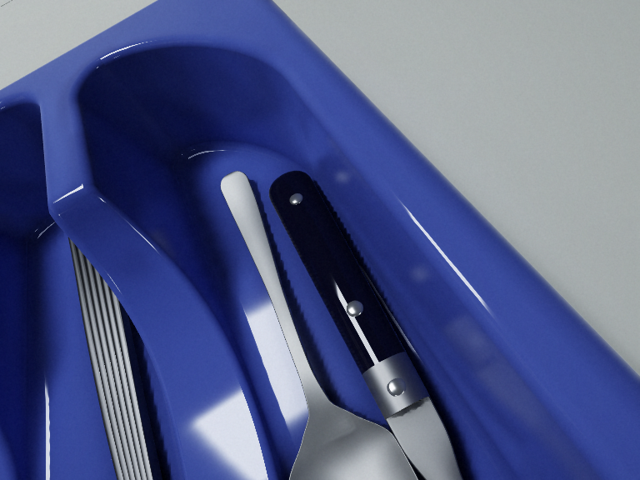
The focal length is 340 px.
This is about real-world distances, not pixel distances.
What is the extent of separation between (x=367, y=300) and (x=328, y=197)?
0.124 ft

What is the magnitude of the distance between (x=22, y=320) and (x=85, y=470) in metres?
0.059

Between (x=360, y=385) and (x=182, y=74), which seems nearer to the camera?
(x=360, y=385)

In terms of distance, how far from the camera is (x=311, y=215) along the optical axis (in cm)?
10.2

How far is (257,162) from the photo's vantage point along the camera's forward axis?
13.2 centimetres

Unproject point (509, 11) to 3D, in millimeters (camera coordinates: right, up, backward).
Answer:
(77, 92, -137)

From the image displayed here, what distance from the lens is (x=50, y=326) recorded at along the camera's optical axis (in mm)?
120

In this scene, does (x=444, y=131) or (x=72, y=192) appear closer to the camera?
(x=72, y=192)

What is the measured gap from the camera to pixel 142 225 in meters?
0.091

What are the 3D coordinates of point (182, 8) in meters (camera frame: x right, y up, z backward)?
(-0.044, 0.074, -0.108)

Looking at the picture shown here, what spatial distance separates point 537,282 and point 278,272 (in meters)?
0.071

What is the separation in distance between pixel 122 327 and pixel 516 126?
143 mm

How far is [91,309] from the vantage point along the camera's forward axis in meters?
0.113

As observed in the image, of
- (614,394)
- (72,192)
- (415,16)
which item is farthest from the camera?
(415,16)

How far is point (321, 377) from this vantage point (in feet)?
0.296

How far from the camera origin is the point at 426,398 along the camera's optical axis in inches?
2.99

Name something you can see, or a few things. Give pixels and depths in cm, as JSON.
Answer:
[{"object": "steel teaspoon", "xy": [328, 425], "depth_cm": 8.1}, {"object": "spoon", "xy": [377, 342], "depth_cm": 8.0}]

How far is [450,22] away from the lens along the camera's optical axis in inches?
5.62
